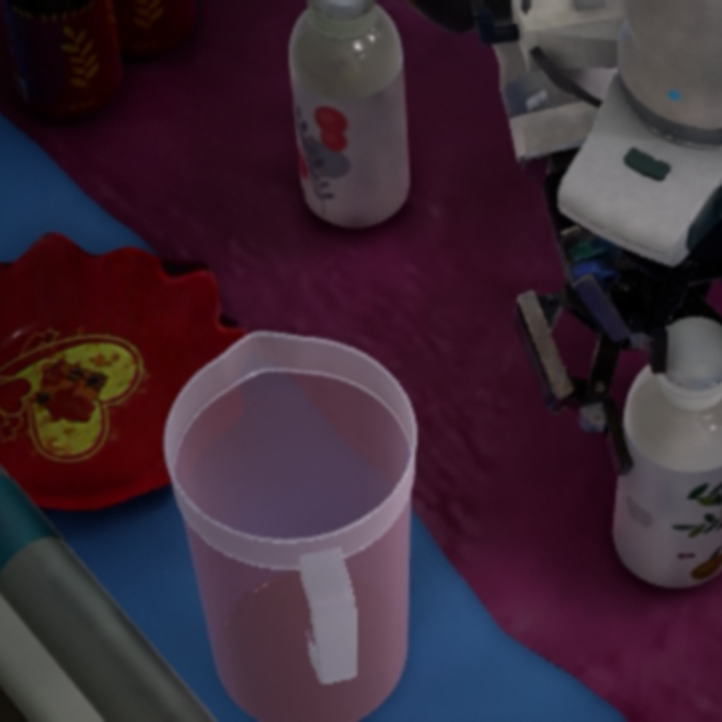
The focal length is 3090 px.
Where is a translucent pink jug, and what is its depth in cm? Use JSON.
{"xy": [255, 476], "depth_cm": 162.7}
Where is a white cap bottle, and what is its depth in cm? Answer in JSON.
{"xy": [359, 179], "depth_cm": 181.1}
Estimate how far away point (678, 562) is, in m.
1.67
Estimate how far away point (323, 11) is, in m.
1.72
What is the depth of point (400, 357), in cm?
179.3
